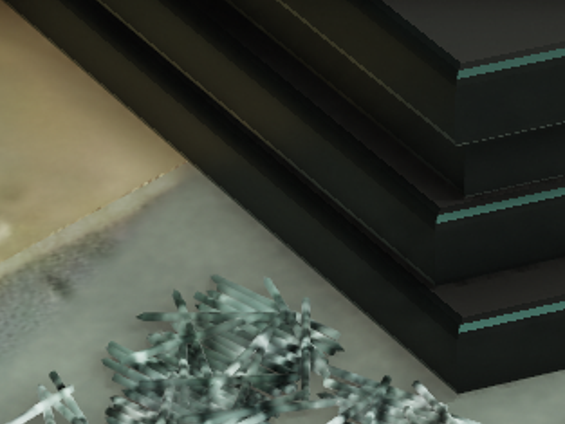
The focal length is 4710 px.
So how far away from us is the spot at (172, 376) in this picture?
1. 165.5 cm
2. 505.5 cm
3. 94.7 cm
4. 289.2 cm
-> 3
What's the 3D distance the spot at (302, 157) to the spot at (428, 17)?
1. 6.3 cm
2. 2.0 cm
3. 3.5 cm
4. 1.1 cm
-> 1
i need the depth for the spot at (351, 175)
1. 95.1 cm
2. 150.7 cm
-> 1
